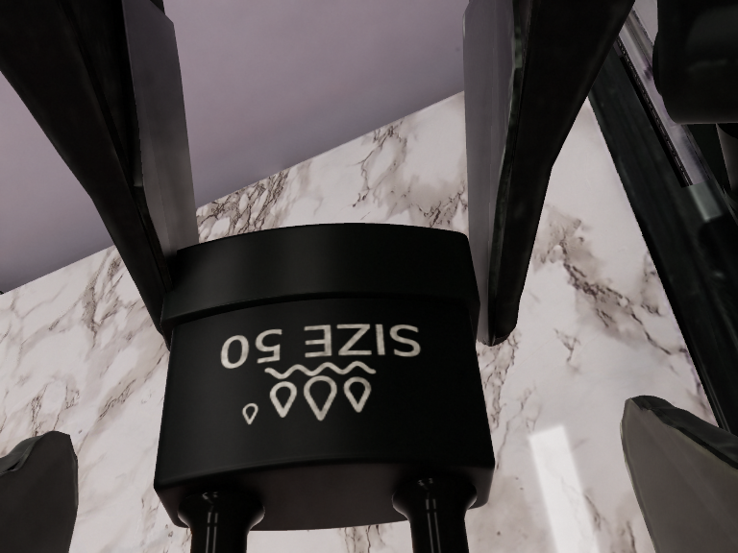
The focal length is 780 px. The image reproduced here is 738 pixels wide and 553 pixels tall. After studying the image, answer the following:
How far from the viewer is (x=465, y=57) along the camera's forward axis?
16.1cm

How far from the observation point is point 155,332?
0.662 meters

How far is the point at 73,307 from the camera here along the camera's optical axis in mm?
750

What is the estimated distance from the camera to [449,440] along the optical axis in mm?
119

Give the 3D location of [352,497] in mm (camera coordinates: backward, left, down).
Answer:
(-124, 3, 35)

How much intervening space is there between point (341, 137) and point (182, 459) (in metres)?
0.665

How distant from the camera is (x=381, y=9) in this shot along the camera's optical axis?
2.213ft

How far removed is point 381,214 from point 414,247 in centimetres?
47.9

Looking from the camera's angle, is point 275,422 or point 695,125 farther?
point 695,125

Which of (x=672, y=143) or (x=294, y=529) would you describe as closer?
(x=294, y=529)

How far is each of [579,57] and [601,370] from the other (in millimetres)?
351

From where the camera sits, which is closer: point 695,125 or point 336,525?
point 336,525

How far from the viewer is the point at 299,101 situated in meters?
0.733

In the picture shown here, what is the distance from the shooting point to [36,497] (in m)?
0.133

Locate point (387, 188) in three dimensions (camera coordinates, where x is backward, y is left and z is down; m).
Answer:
(-0.636, -0.015, -0.072)

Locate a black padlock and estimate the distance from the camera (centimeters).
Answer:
(261,397), 12.2 centimeters

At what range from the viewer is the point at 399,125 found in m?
0.685
